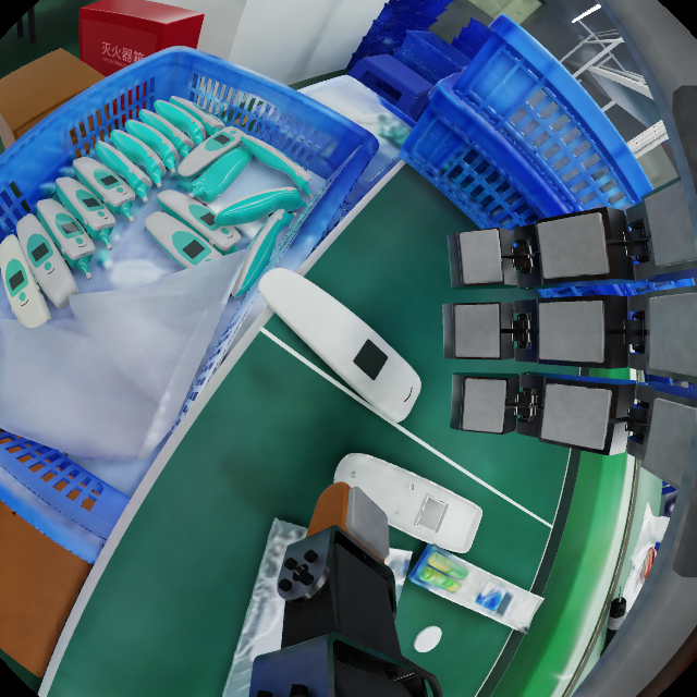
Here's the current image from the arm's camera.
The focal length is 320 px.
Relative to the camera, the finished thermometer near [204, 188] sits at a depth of 349 mm.
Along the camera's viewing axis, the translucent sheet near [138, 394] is 277 mm out.
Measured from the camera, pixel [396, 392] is 210 mm away.
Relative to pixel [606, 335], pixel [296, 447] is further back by 77 mm.
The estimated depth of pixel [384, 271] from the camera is 249 mm.
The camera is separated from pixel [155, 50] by 529 mm.
